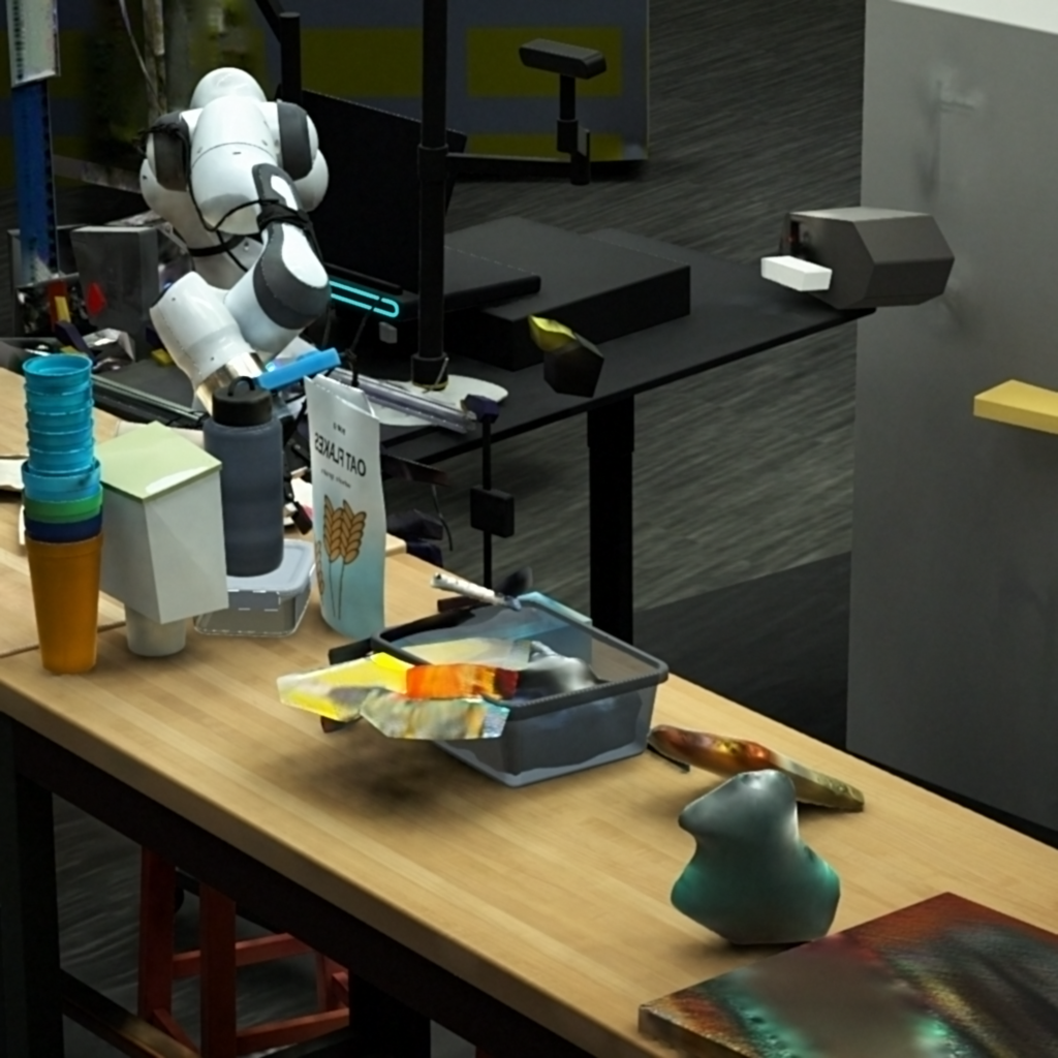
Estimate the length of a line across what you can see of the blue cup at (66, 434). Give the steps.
Physical span ≈ 7.0 cm
Edges: (27, 438), (92, 433)
Span in pixels = sqrt((92 - 27)^2 + (438 - 433)^2) = 65 px
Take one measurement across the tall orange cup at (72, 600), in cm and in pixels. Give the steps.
Physical span ≈ 7.1 cm
Edges: (34, 602), (98, 599)
Span in pixels = sqrt((98 - 34)^2 + (602 - 599)^2) = 64 px
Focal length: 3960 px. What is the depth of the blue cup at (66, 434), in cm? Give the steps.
Depth = focal length * physical span / span in pixels = 3960 * 7.0 / 65 = 426.5 cm
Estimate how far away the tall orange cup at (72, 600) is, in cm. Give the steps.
Depth = focal length * physical span / span in pixels = 3960 * 7.1 / 64 = 439.3 cm
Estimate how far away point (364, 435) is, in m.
4.391
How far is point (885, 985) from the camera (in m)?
3.599
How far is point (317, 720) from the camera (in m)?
4.252
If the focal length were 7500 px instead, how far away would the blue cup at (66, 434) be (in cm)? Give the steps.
Depth = focal length * physical span / span in pixels = 7500 * 7.0 / 65 = 807.7 cm
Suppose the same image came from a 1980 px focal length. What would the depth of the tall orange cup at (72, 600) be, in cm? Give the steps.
Depth = focal length * physical span / span in pixels = 1980 * 7.1 / 64 = 219.7 cm
